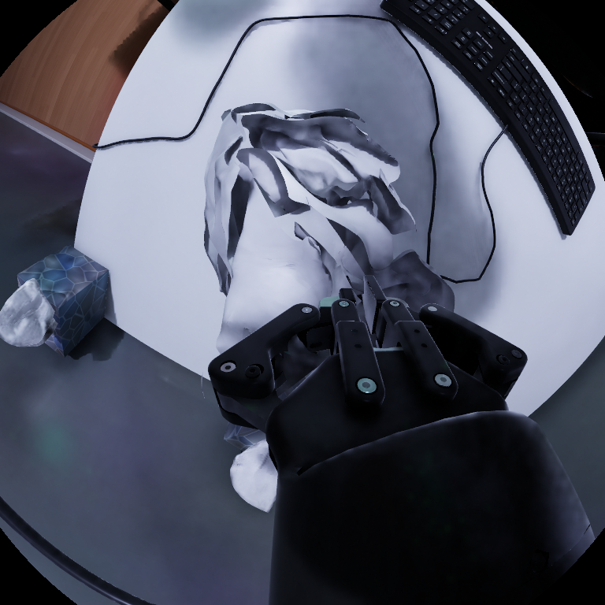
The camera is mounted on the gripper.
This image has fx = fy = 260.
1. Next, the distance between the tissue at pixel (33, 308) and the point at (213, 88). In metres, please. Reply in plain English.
They're about 0.330 m apart.
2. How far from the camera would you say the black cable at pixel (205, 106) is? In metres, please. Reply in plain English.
Depth: 0.227 m.
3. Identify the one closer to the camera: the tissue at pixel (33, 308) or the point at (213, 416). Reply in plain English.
It's the tissue at pixel (33, 308).
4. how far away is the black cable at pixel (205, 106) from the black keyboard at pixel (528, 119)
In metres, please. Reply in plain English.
Around 0.415 m, point to point.
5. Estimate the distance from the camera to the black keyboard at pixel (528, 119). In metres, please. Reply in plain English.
Roughly 0.189 m.
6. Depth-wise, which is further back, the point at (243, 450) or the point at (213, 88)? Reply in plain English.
The point at (243, 450), by depth.
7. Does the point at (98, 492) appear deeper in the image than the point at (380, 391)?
Yes.
